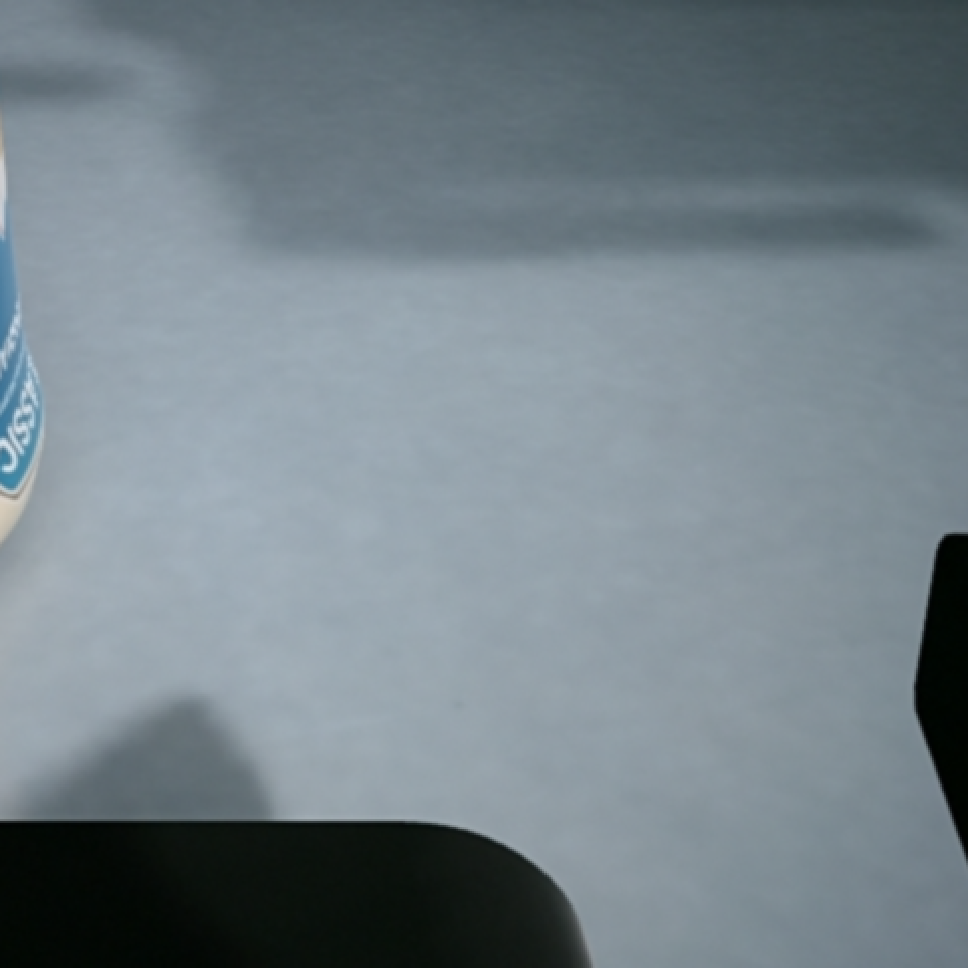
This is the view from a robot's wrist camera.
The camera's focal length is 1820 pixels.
Prompt: In the direction the gripper is pointing, how far off is the spot at pixel (35, 593)? Use cm.
Response: Roughly 13.4cm.

Prompt: Are the gripper and the spot at pixel (35, 593) aligned to within 3.1cm? Yes or no?
Response: No

Prompt: Which one, up or down in the camera frame, makes the tool point straight at the spot at pixel (152, 718)?
Response: In the picture, down.

